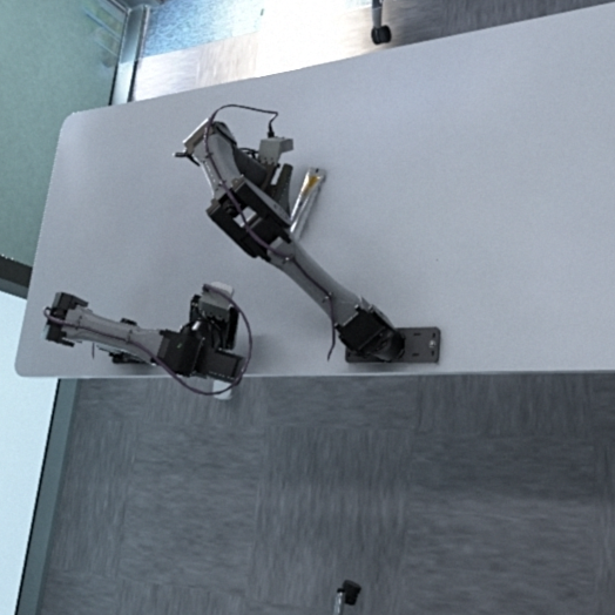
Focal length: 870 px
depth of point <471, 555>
2.31 m

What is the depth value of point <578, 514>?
2.19 m

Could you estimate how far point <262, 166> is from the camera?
1.78 m

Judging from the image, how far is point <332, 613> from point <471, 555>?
0.44 m

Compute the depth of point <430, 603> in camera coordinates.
2.33 m

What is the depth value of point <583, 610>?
2.13 m

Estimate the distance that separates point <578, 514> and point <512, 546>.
0.19 m

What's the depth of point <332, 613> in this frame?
2.47 m

